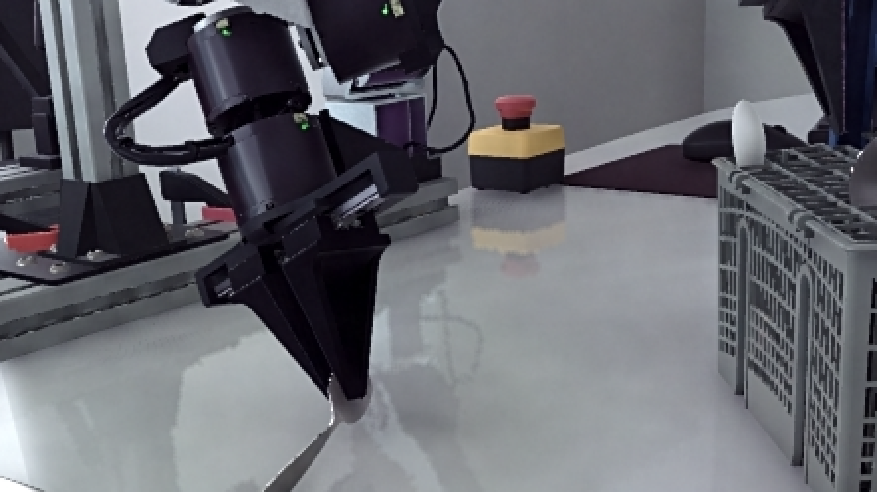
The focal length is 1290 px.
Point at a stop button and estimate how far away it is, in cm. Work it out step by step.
Position in the image: (506, 163)
Opposite edges: (468, 144), (565, 144)
Span in the image = 565 − 468 = 97 px
Physical span ≈ 9.6 cm
Distance = focal length × physical span ÷ span in the image = 1290 × 9.6 ÷ 97 = 127.7 cm
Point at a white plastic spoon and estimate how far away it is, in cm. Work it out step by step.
Position in the image: (751, 141)
Opposite edges: (749, 101), (749, 164)
Span in the image = 164 − 101 = 63 px
Physical span ≈ 3.3 cm
Distance = focal length × physical span ÷ span in the image = 1290 × 3.3 ÷ 63 = 67.6 cm
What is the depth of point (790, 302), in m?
0.584
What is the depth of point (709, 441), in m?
0.633
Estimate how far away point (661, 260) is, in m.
0.978
